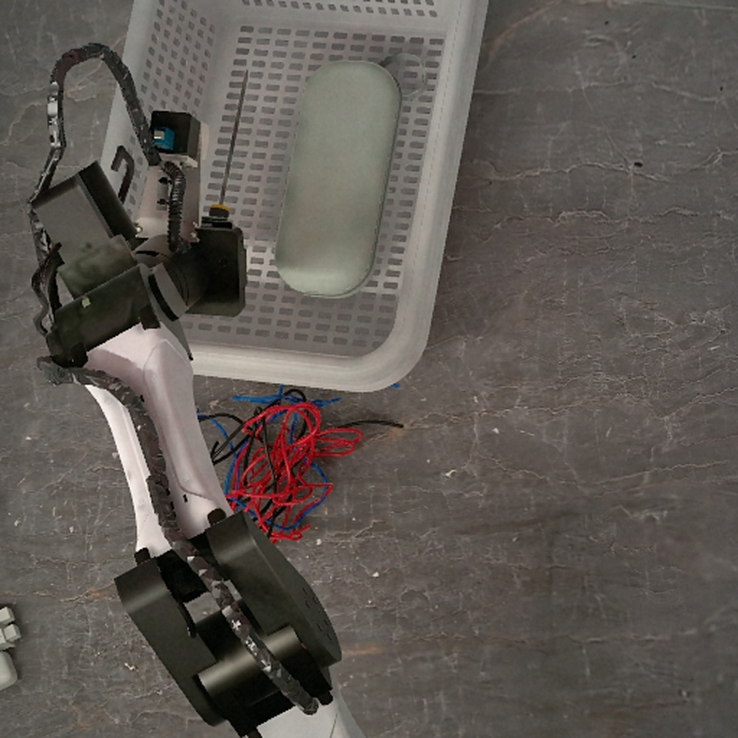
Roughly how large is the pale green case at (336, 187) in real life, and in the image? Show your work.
Actual size ≈ 18.8 cm
Endpoints: (306, 295), (372, 62)
Apparent size = √((372 − 306)² + (295 − 62)²) = 242 px
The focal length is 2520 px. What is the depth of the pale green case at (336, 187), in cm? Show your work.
Depth = focal length × actual size ÷ apparent size = 2520 × 18.8 ÷ 242 = 195.8 cm
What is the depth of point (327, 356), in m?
1.82
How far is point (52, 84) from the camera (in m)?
1.68
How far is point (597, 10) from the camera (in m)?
1.98
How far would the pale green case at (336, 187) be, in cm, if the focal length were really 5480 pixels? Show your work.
Depth = focal length × actual size ÷ apparent size = 5480 × 18.8 ÷ 242 = 425.7 cm
